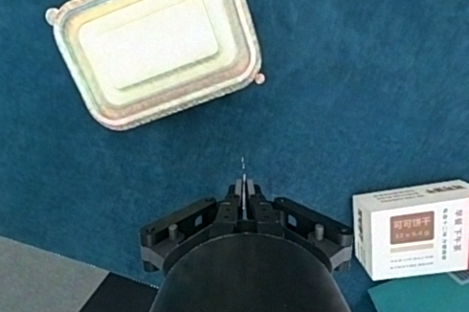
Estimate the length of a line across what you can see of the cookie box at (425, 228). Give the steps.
True size ≈ 11.1 cm
Endpoints: (420, 185), (431, 273)
Apparent size = √((431 - 420)² + (273 - 185)²) = 89 px
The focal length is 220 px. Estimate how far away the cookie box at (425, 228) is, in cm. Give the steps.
Depth = focal length × true size / apparent size = 220 × 11.1 / 89 = 27.4 cm
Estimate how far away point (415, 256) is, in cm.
27.8
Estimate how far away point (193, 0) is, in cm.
20.2
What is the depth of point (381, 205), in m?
0.278
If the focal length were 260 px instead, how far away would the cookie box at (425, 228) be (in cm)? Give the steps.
Depth = focal length × true size / apparent size = 260 × 11.1 / 89 = 32.4 cm
